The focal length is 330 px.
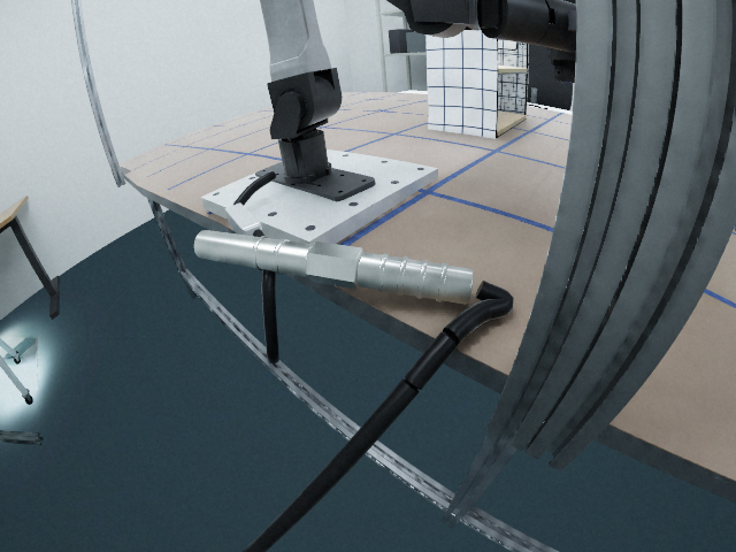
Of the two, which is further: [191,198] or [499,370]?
[191,198]

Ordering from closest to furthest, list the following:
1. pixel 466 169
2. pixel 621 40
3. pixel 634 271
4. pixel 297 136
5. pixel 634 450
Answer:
pixel 621 40
pixel 634 271
pixel 634 450
pixel 297 136
pixel 466 169

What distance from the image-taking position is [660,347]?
0.086 metres

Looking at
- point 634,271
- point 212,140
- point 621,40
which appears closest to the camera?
point 621,40

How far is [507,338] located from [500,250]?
0.374 feet

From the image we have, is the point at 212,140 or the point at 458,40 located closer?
the point at 458,40

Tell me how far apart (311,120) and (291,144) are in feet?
0.158

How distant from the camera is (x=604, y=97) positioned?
0.067 metres

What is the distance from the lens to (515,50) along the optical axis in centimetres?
69.6

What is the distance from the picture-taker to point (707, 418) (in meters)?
0.126

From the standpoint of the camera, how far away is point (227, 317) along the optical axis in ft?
3.685

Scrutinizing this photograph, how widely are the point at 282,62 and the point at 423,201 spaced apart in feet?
0.792

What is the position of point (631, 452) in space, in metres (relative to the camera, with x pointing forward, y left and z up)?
(0.148, -0.176, -0.118)

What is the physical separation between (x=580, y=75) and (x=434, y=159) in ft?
1.585

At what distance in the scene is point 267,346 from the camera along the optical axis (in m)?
0.281

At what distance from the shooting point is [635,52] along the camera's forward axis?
0.188 ft

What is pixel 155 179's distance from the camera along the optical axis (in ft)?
2.201

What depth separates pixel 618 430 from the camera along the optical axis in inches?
5.93

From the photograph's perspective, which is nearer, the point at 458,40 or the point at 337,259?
the point at 337,259

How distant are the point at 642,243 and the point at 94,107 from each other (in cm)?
118.6

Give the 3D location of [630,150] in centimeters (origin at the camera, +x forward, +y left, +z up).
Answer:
(6.9, -7.6, 3.6)

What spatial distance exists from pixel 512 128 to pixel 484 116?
0.470ft

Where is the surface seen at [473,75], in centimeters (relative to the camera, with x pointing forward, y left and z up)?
(57.0, -21.7, 41.3)
